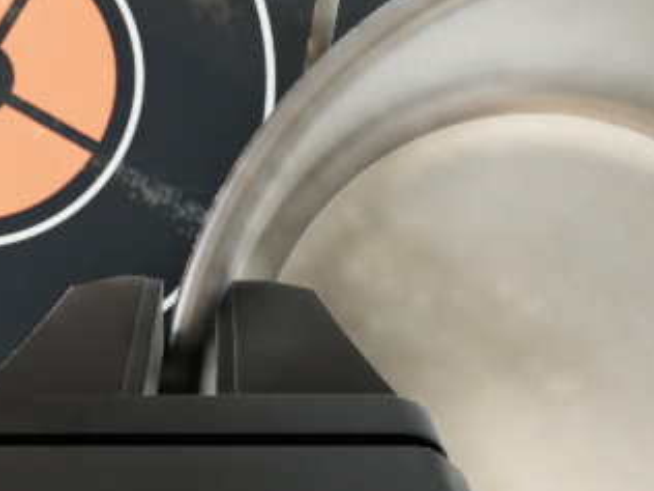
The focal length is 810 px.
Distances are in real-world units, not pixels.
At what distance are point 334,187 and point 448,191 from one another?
0.066 ft

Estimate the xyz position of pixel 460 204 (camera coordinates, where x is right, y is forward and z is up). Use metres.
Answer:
(0.023, 0.144, 0.007)

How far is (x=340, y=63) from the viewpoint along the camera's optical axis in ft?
0.300

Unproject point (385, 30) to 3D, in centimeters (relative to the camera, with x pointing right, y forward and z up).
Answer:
(0.6, 9.2, 2.4)

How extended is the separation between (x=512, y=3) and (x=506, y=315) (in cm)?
5.8

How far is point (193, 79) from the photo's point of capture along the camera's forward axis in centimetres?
14.4

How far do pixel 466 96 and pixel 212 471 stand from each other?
11.8 centimetres

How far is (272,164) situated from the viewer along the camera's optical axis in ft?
0.297

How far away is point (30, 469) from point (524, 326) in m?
0.122

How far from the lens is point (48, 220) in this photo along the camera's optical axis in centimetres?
13.8

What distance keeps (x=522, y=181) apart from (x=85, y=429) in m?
0.122

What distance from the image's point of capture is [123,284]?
9.5 centimetres

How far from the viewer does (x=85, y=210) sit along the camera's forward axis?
13.9 cm

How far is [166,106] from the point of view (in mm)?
143

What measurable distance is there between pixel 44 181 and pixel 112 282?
0.052 metres

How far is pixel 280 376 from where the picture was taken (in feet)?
0.254

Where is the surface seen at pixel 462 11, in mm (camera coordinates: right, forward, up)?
(15, 98, 27)

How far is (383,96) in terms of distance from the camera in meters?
0.121
